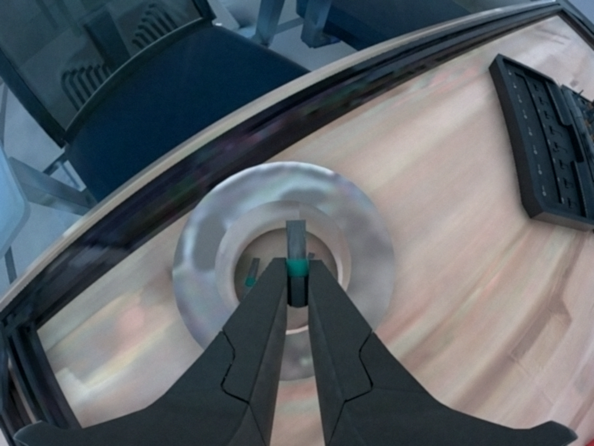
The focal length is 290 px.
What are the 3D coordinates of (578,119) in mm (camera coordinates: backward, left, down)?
(-178, -273, -101)

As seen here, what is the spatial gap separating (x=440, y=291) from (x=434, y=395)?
0.201 feet

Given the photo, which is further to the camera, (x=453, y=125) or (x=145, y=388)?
(x=453, y=125)

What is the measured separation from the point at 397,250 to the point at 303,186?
0.070m

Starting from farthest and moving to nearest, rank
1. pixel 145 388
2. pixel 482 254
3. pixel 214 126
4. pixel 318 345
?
1. pixel 214 126
2. pixel 482 254
3. pixel 145 388
4. pixel 318 345

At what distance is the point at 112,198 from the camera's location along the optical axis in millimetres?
169

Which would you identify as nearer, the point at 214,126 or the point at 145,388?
the point at 145,388

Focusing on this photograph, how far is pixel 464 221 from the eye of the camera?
16.6cm

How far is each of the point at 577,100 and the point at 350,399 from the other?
36.5cm

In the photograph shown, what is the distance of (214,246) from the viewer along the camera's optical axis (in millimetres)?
120

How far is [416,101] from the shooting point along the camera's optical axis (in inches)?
7.66

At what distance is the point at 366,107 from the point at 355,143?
33mm

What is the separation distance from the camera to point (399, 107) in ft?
0.631

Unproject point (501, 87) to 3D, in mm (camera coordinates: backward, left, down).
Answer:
(-191, -176, -116)

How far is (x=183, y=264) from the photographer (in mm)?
118

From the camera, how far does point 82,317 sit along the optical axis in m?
0.144

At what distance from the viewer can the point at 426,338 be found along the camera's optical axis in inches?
5.69
